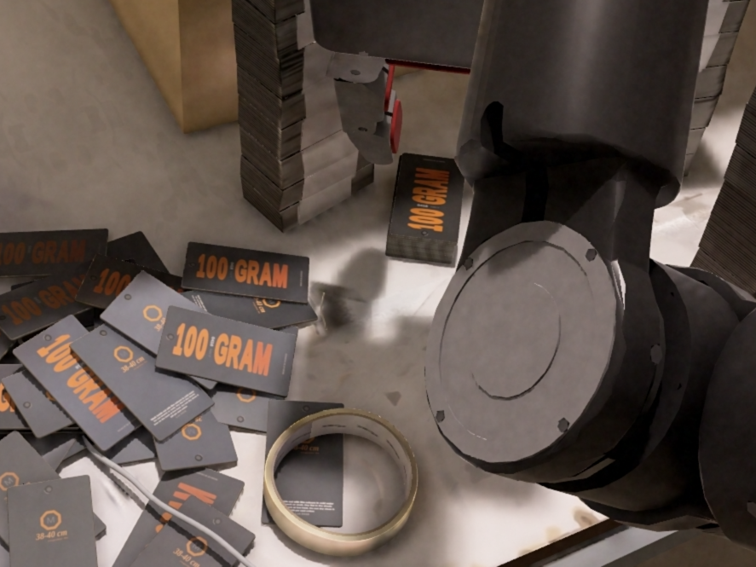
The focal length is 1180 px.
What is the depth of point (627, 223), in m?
0.317
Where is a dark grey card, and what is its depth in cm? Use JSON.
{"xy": [271, 281], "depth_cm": 84.7}
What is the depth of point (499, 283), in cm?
34.1
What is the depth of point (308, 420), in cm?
74.5
